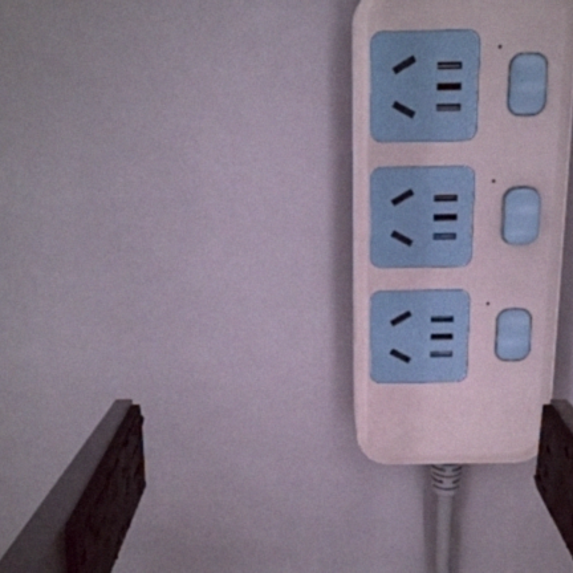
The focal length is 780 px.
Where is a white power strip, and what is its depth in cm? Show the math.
Pixel: (429, 195)
Opposite edges: (353, 248), (563, 248)
Size in pixels = 563 − 353 = 210 px
True size ≈ 7.0 cm
Distance = focal length × true size ÷ size in pixels = 780 × 7.0 ÷ 210 = 26.0 cm
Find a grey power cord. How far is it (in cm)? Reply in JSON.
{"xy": [441, 531], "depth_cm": 30.1}
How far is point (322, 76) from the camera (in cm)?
26.8
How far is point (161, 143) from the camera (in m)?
0.28
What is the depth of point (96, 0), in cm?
26.2
